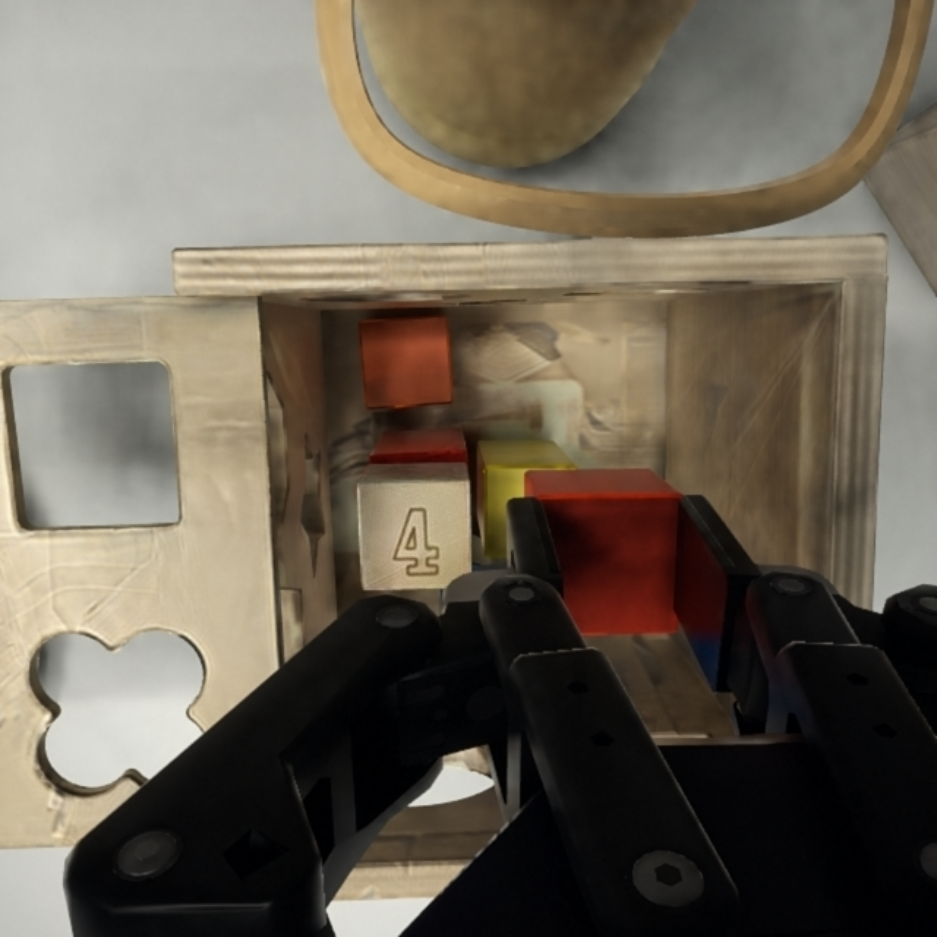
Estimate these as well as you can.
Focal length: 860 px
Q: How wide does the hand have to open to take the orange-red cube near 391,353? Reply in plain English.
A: About 2.9 cm.
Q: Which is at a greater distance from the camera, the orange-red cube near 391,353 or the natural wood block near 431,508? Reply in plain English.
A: The orange-red cube, I'd say.
